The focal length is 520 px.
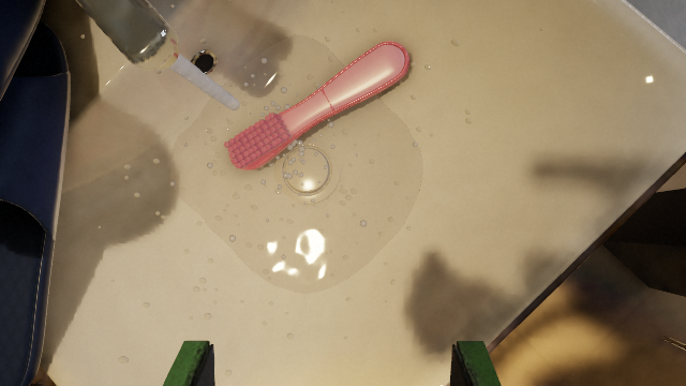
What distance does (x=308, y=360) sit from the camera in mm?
406

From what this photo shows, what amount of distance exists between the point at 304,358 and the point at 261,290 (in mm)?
69

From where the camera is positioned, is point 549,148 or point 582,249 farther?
point 549,148

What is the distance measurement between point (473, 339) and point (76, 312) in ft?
0.963

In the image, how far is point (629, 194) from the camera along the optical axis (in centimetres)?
33.0

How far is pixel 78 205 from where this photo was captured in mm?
428

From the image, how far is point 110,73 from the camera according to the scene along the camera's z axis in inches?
15.18

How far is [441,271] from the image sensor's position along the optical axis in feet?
1.280

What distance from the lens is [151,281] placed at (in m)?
0.425

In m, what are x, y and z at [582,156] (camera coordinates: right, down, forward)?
(0.164, -0.025, 0.356)

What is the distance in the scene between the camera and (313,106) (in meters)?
0.430

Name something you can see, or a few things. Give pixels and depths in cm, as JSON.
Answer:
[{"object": "pink scrub brush", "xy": [302, 116], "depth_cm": 43.3}]

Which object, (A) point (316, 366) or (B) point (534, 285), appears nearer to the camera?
(B) point (534, 285)

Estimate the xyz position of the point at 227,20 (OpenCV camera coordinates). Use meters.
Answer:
(-0.092, -0.138, 0.419)

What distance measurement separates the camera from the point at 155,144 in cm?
45.0

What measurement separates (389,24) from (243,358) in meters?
0.291

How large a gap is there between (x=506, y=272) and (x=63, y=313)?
1.070 ft

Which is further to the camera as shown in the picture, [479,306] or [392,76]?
[392,76]
